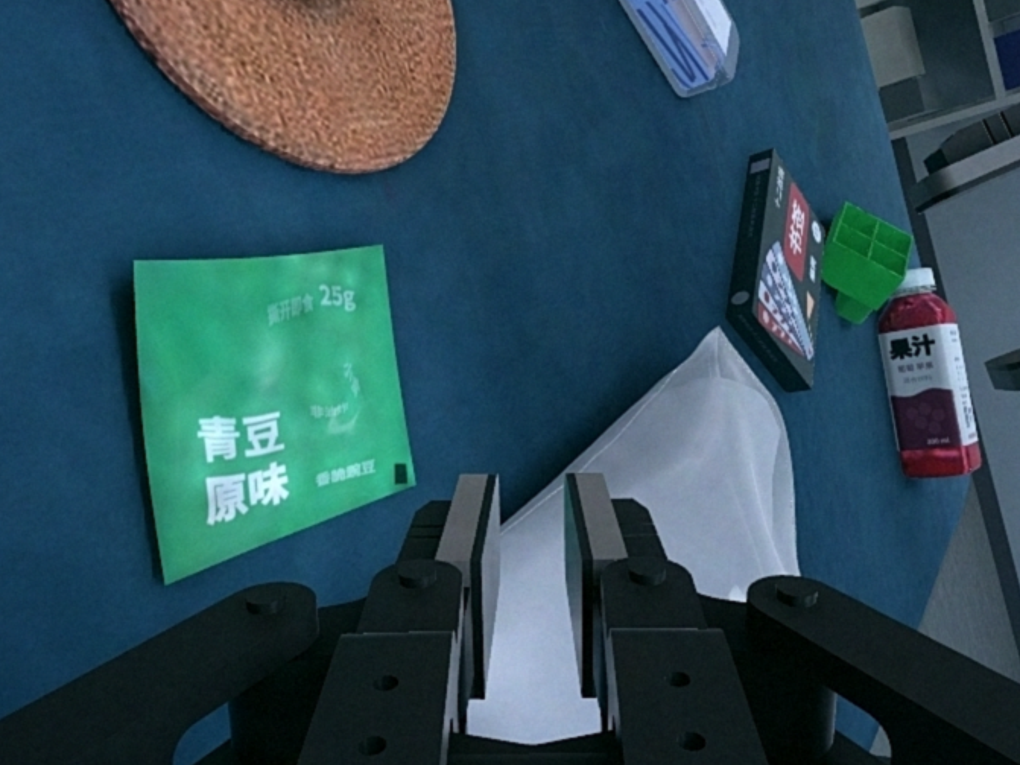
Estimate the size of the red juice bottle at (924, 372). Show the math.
Actual size ≈ 16.8 cm
Edge pixels: (910, 287), (943, 477)
Apparent size = √((943 - 910)² + (477 - 287)²) = 193 px
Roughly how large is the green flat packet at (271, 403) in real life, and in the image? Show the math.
Actual size ≈ 8.7 cm
Edge pixels: (251, 258), (289, 533)
Apparent size = √((289 - 251)² + (533 - 258)²) = 278 px
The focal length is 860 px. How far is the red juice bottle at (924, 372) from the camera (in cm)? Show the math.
Depth = focal length × actual size / apparent size = 860 × 16.8 / 193 = 74.9 cm
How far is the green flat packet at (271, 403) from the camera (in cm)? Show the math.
Depth = focal length × actual size / apparent size = 860 × 8.7 / 278 = 26.9 cm
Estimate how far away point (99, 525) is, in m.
0.227
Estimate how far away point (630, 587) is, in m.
0.111
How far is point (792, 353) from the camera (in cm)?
56.7
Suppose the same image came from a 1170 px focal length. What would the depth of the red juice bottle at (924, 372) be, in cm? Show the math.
Depth = focal length × actual size / apparent size = 1170 × 16.8 / 193 = 101.8 cm
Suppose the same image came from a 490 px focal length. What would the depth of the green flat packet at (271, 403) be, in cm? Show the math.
Depth = focal length × actual size / apparent size = 490 × 8.7 / 278 = 15.3 cm
